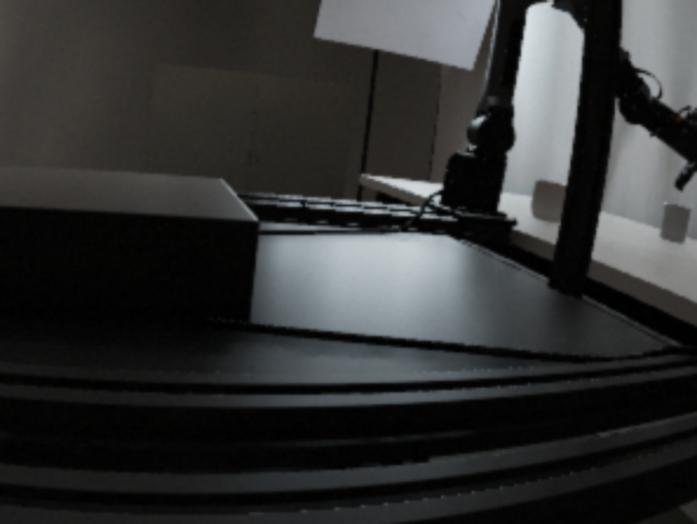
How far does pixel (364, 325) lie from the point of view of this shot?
15.2 inches
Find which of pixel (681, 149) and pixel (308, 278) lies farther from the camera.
Pixel (681, 149)
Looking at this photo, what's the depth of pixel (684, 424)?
9.1 inches
